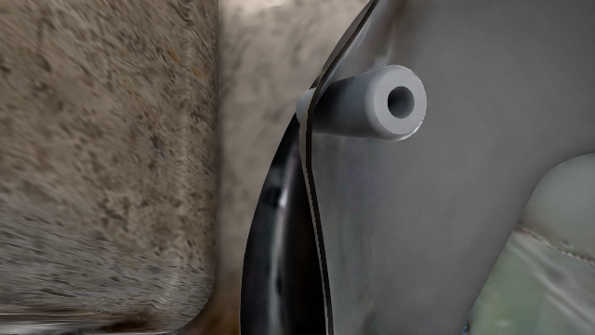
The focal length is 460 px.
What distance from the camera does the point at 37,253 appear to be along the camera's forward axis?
0.224m

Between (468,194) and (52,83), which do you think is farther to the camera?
(52,83)

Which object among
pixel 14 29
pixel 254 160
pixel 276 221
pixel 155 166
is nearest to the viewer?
pixel 276 221

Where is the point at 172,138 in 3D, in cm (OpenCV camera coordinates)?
(-9.8, -2.3, 36.1)

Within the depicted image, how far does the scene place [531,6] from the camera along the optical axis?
18.9 cm

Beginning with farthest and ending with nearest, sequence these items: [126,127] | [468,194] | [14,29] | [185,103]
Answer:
[185,103], [126,127], [14,29], [468,194]

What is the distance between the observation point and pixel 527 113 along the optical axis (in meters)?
0.217

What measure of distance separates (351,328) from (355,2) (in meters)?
0.352

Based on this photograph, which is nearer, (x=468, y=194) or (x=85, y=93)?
(x=468, y=194)

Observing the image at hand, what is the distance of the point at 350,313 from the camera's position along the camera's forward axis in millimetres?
176

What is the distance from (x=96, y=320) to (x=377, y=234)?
0.214 m

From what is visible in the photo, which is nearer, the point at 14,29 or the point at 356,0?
the point at 14,29

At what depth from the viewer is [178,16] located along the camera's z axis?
16.02 inches

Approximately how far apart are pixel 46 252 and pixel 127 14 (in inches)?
7.17

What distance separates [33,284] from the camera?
0.752 ft

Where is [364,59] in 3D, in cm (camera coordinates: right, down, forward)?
(2.3, -3.8, 16.0)

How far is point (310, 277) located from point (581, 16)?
15.3cm

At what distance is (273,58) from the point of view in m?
0.452

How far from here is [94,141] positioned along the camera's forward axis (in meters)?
0.274

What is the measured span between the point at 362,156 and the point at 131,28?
226 millimetres

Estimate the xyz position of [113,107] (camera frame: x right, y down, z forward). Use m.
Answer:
(-0.118, -0.039, 0.297)

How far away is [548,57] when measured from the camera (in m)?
0.203
